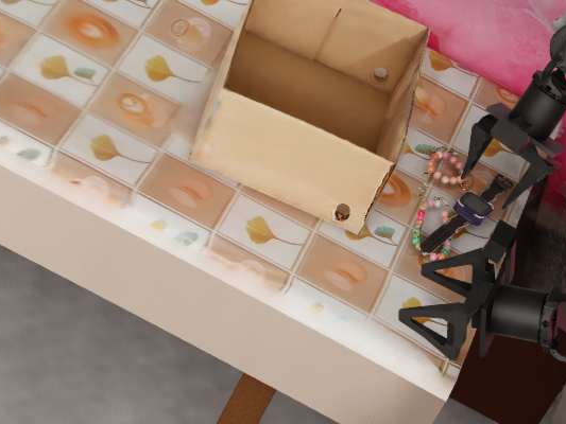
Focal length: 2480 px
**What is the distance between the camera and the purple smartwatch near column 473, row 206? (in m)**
3.10

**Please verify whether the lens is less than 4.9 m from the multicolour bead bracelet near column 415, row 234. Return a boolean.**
true

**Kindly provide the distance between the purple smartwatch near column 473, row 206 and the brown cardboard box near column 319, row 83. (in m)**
0.26

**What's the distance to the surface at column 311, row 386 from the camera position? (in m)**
2.91

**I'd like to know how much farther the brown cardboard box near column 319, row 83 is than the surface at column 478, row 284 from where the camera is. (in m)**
0.44

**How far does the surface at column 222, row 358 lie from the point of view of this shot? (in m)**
2.93

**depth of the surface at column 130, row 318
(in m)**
3.48

